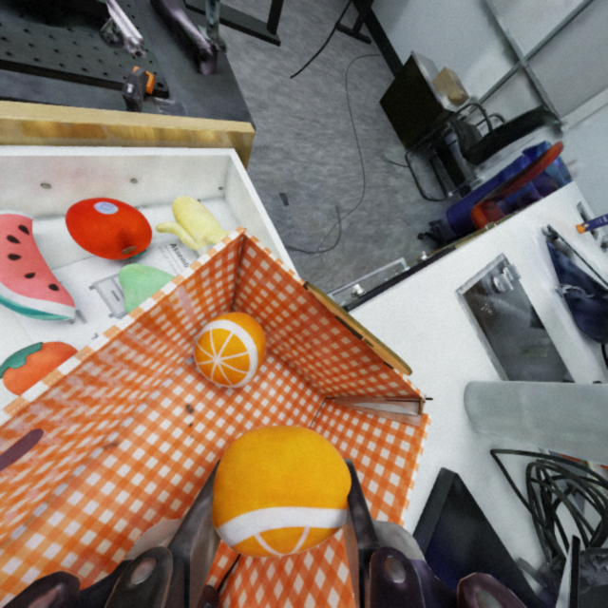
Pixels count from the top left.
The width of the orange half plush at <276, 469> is 1.9 inches.
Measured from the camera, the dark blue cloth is 24.7 inches away.
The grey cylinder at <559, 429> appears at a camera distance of 9.0 inches.
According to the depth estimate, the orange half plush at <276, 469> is 2.8 inches from the camera.
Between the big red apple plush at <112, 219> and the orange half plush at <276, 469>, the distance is 12.9 inches.
